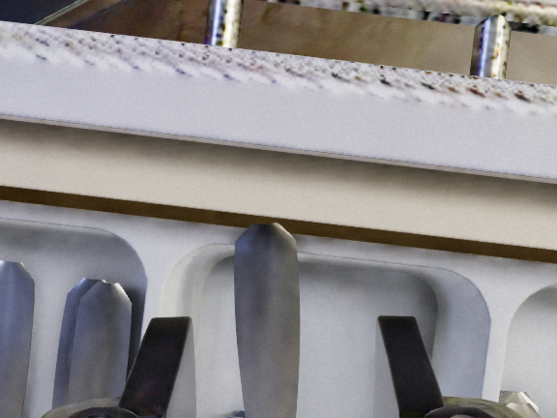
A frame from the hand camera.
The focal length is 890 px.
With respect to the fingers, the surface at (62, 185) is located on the left.
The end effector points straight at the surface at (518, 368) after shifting 7 cm right and 5 cm down.
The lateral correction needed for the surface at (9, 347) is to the left.
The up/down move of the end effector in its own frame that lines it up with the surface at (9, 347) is 5 cm down.
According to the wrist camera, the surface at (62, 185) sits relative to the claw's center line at 2 cm up.
